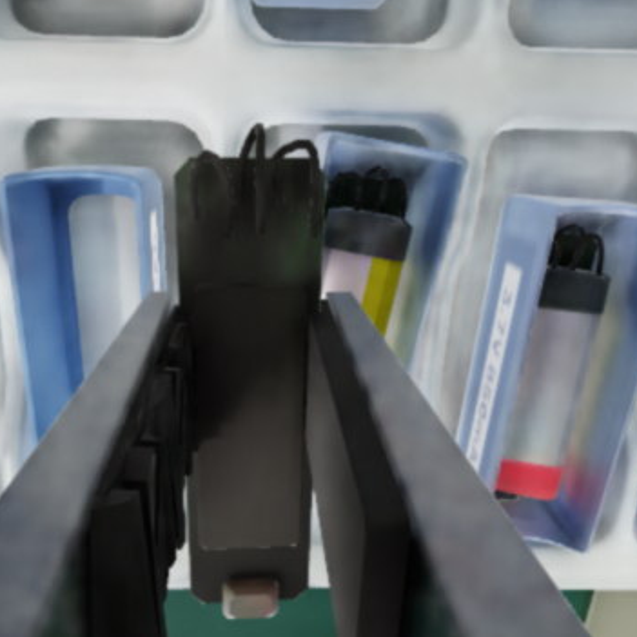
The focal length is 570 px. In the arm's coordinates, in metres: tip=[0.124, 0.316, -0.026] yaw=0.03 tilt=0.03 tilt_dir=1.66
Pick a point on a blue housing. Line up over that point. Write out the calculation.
Blue housing: pixel (39, 225)
Where the gripper would land: (251, 271)
Offset right in the image: about -0.045 m
Offset up in the image: about 0.012 m
Image right, in the arm's axes = (cos(yaw), sin(yaw)) = (cos(0.03), sin(0.03)) = (1.000, 0.030)
Image up, in the arm's axes = (-sin(yaw), cos(yaw)) = (-0.030, 1.000)
Move = offset right * image right + offset up * image up = -0.045 * (1.000, 0.030) + 0.012 * (-0.030, 1.000) = (-0.045, 0.011) m
Goal = tip + move = (0.124, 0.316) + (-0.045, 0.011) = (0.079, 0.327) m
Distance to move = sqrt((-0.045)^2 + 0.011^2) = 0.046 m
Lined up before the move (within 0.02 m)? 0.046 >= 0.02, so no
